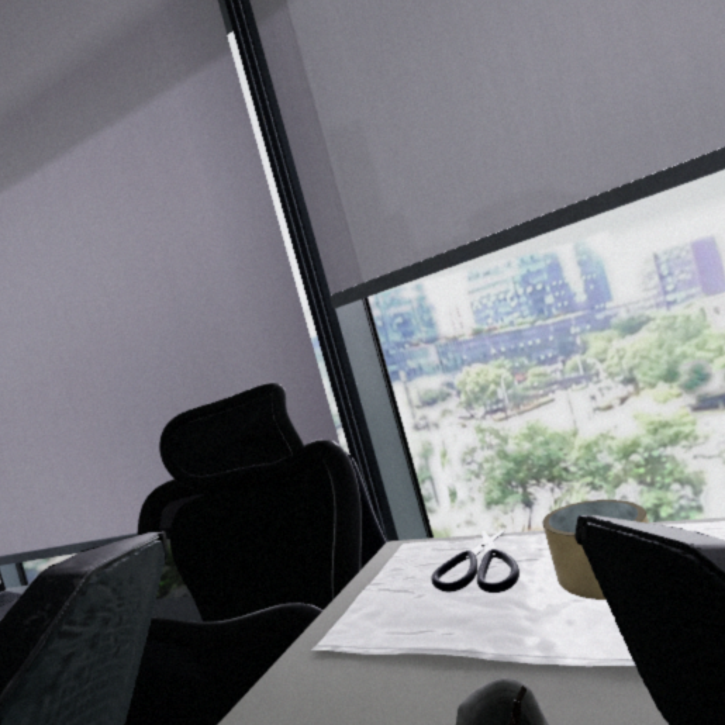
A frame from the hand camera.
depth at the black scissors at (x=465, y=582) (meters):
0.514
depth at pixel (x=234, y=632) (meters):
0.726
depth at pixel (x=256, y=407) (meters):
0.909
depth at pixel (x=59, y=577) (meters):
0.064
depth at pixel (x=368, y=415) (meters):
1.094
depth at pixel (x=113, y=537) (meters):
1.273
